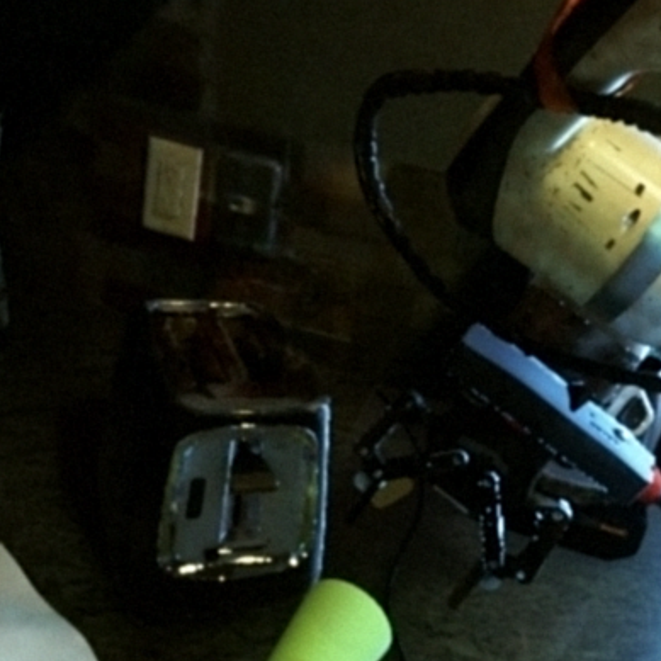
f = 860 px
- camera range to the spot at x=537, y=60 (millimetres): 387
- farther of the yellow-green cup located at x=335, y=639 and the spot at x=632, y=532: spot at x=632, y=532
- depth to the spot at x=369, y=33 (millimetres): 989
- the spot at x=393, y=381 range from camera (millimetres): 1131
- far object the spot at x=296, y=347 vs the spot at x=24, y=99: spot at x=24, y=99
